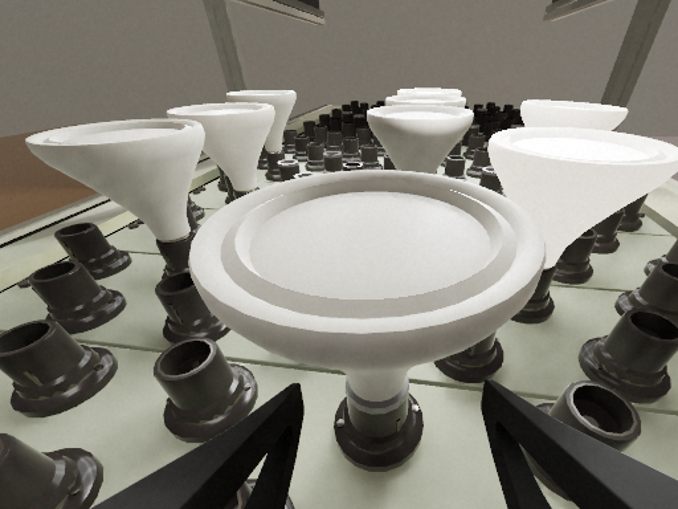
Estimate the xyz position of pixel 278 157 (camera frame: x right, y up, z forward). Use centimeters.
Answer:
(-10.3, 18.2, 66.5)

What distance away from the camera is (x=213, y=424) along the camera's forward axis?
0.641ft

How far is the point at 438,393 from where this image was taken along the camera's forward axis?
0.20 meters

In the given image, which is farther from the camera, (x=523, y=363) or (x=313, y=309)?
(x=523, y=363)

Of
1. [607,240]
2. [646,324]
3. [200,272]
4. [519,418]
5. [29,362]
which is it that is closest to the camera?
[519,418]

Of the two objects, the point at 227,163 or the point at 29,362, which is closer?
the point at 29,362

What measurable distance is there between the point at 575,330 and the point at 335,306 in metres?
0.28

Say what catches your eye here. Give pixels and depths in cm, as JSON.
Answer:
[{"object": "white light bulb", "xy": [246, 130], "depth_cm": 39.8}]

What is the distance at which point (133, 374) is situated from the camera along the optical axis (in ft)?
0.84

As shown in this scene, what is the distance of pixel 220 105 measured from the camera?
470 millimetres

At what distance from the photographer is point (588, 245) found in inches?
10.76

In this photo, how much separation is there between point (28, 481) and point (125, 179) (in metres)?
0.21

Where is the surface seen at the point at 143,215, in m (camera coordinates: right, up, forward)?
(-0.171, 0.029, 0.319)

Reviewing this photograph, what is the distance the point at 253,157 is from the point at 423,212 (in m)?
0.35

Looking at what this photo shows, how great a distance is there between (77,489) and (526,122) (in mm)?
529

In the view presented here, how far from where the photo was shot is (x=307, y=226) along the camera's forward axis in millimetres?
124

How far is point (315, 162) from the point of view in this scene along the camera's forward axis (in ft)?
2.35

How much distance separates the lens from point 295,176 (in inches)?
20.26
